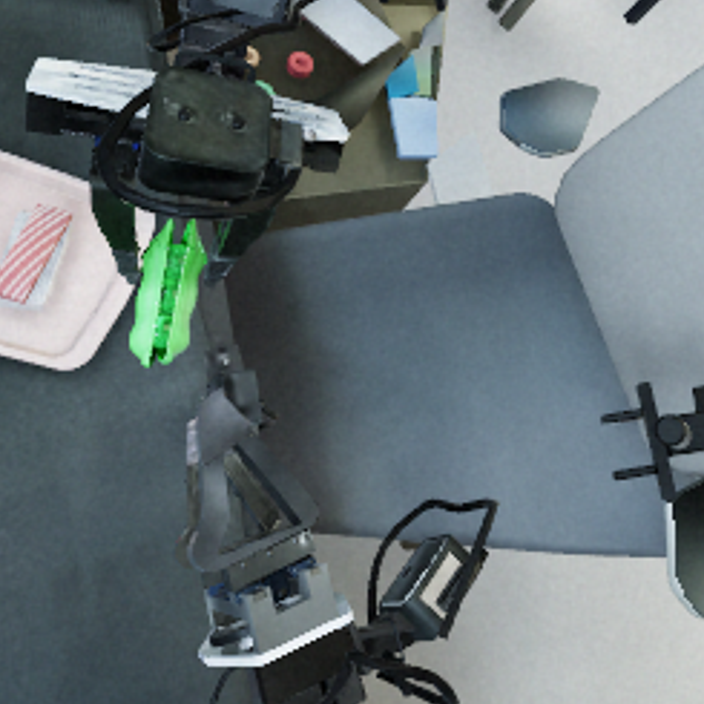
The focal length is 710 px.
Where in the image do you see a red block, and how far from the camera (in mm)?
(30, 242), 586 mm

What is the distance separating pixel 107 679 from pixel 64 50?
507 millimetres

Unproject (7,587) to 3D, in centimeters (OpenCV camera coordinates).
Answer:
(-21.9, 14.3, 57.3)

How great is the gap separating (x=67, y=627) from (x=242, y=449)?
0.904ft

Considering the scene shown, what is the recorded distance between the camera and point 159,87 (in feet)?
0.942

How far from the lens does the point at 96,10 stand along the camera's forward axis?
2.248 feet

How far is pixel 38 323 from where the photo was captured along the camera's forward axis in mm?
610

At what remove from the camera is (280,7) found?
332mm

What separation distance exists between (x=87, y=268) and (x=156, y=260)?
21.9cm

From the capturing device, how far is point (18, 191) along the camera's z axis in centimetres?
62.7

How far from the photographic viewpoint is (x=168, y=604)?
59.6cm

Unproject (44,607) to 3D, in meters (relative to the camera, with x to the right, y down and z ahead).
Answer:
(-0.196, 0.158, 0.576)

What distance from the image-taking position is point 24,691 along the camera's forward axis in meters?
0.564

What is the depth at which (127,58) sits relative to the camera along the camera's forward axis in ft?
2.241
